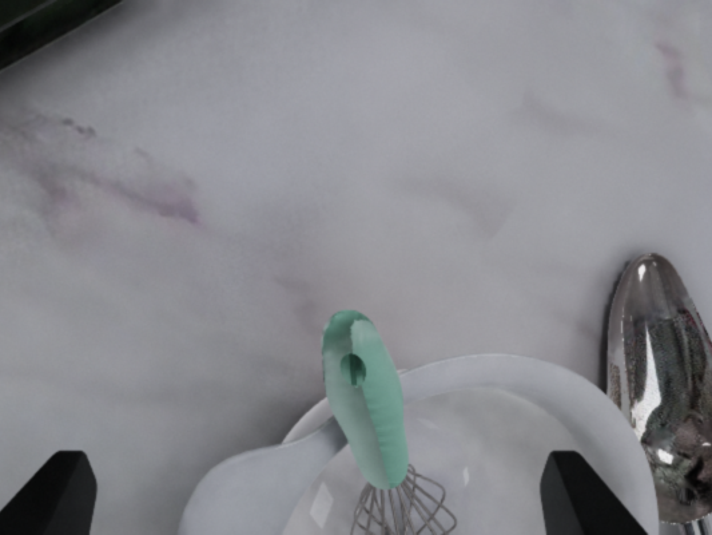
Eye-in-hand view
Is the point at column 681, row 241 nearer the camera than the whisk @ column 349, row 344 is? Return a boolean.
false

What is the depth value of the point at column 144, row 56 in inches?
13.7 inches

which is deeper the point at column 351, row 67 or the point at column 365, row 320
the point at column 351, row 67

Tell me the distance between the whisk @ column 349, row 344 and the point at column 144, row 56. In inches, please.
9.3 inches

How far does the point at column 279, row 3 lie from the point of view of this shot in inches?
14.5 inches

